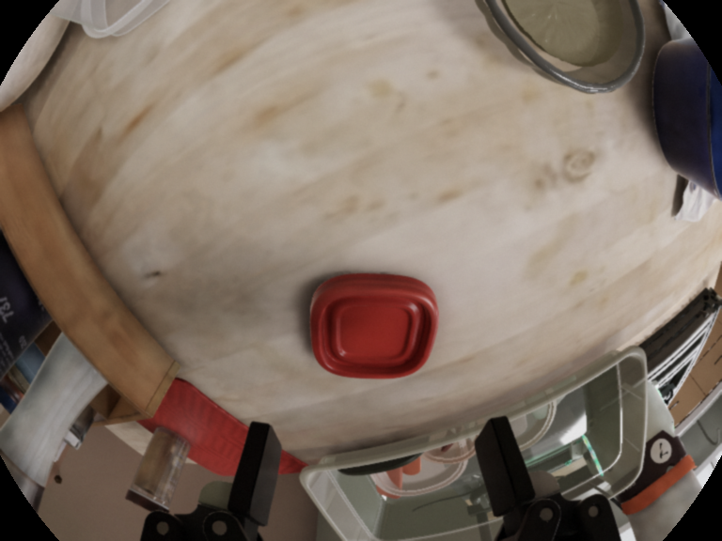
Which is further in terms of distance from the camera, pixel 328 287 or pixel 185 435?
pixel 185 435

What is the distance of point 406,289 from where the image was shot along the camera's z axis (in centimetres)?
12.7

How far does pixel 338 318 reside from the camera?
141 mm

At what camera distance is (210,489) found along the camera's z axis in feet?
0.20

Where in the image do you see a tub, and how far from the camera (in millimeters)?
(546,422), 248 millimeters

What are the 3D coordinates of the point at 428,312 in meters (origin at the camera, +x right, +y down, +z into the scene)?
(0.033, 0.020, 0.133)

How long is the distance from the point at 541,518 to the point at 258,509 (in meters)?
0.09

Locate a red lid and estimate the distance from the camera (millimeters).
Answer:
[392,332], 147 millimeters

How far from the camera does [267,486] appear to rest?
0.07m

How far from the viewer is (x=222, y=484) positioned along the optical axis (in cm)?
6.4

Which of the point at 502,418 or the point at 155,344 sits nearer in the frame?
the point at 502,418

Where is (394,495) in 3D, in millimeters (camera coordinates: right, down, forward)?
(44, 298, 284)

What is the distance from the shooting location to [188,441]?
0.795 ft

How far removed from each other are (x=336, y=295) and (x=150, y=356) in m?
0.15

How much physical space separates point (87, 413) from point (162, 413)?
85 millimetres

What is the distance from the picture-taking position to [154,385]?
14.5 centimetres

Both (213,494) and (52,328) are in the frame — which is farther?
(52,328)

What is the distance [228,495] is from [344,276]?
0.345ft

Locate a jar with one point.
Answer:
(165, 449)

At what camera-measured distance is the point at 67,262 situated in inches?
4.30
